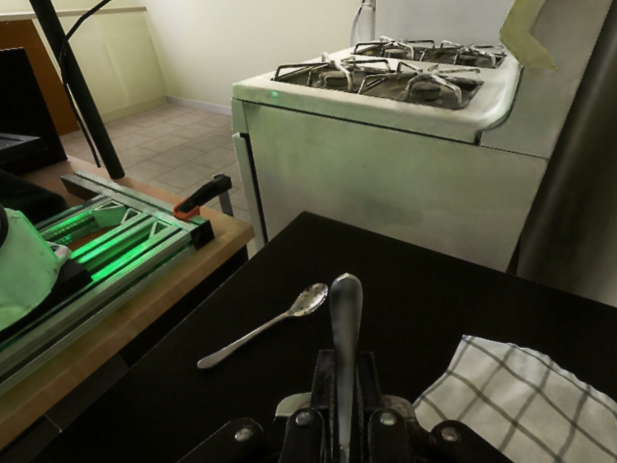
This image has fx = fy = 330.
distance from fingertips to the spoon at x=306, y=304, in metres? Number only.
0.292

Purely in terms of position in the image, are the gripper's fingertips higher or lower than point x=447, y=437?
higher

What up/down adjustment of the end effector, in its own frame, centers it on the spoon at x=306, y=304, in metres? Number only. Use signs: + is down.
0.090

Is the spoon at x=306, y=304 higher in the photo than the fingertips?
yes

